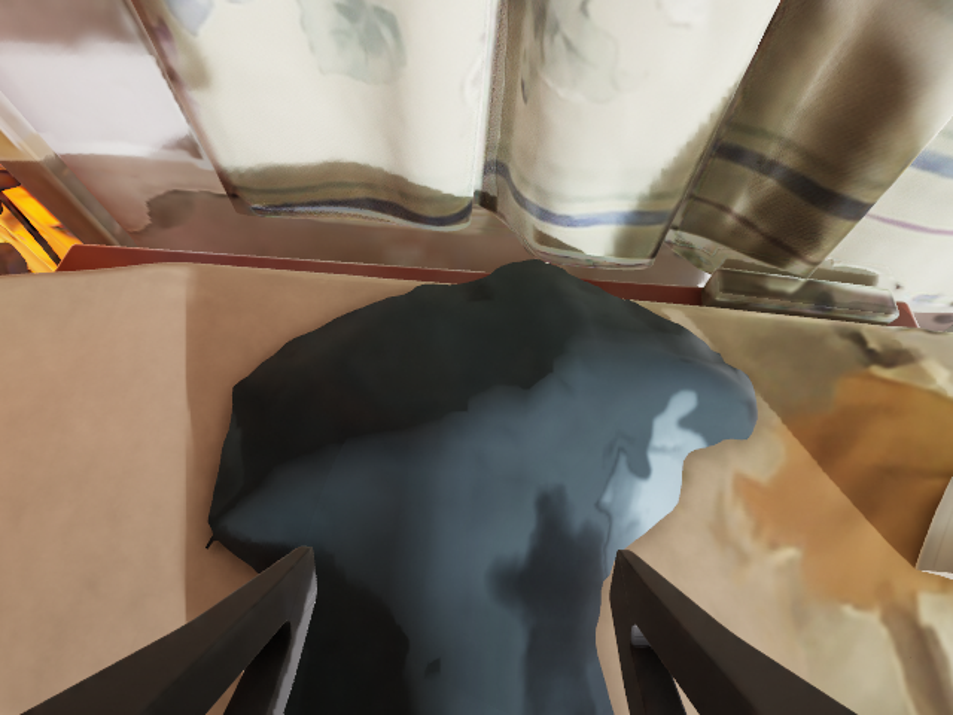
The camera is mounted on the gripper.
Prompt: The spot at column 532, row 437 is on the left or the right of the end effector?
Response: Right.

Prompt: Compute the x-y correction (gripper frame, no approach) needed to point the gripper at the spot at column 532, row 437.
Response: Right by 2.7 cm, then down by 3.1 cm.

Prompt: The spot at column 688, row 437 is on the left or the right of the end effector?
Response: Right.

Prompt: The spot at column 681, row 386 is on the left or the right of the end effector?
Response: Right.

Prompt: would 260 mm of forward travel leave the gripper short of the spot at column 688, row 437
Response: No.

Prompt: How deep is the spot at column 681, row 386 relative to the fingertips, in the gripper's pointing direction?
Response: ~16.6 cm.

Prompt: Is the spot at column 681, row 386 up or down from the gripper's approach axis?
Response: Down.

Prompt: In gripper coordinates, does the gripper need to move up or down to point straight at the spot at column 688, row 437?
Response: Down.

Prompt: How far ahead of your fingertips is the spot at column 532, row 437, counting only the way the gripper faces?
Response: ~11.3 cm.

